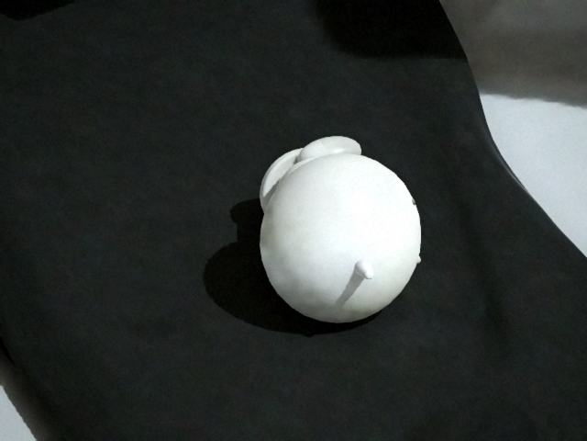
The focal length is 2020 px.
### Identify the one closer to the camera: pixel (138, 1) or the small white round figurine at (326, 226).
small white round figurine at (326, 226)

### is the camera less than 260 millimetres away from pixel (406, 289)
No.

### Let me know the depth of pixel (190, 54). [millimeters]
702

